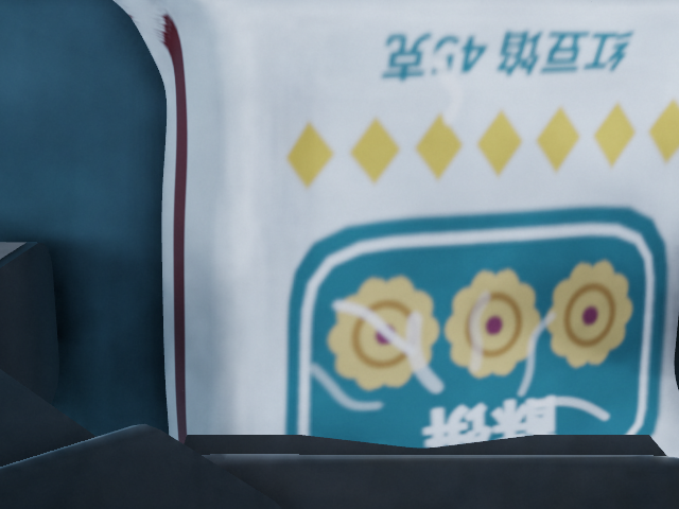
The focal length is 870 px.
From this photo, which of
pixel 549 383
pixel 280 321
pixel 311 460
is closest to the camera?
pixel 311 460

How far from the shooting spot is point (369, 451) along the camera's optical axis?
56 mm

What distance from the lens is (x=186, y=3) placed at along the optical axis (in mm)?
93

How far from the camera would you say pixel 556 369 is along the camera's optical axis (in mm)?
118

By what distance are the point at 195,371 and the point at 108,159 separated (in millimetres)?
33

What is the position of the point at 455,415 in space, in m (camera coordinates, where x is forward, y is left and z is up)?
(0.114, -0.015, -0.021)

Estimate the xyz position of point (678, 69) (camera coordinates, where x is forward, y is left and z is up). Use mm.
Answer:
(115, -44, 24)

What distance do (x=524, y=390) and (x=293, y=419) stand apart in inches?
1.32

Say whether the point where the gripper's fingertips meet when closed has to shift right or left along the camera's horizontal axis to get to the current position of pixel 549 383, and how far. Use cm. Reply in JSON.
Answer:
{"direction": "right", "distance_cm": 2.5}

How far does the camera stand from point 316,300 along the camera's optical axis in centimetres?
10.1

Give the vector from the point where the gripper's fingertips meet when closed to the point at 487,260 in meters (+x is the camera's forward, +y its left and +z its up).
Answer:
(-0.013, -0.015, 0.006)

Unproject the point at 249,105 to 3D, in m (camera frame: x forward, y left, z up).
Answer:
(0.090, 0.009, 0.016)

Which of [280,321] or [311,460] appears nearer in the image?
[311,460]

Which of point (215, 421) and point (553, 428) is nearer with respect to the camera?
point (215, 421)

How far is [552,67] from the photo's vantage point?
0.354 ft

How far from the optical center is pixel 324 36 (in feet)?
0.306

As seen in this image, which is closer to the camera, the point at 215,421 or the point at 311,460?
the point at 311,460

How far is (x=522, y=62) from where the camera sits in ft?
0.348

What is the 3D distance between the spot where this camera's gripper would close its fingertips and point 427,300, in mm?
17

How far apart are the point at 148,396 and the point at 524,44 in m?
0.071

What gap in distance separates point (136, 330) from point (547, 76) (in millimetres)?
66

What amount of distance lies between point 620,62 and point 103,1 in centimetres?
6.7

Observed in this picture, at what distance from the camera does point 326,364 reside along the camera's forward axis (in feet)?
0.339

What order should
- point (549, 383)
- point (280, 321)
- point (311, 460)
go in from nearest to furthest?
point (311, 460)
point (280, 321)
point (549, 383)

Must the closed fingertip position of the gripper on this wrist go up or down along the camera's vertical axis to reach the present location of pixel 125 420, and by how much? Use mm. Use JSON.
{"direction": "down", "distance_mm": 18}

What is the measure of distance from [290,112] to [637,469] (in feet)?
0.182

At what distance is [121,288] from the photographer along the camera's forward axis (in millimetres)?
122
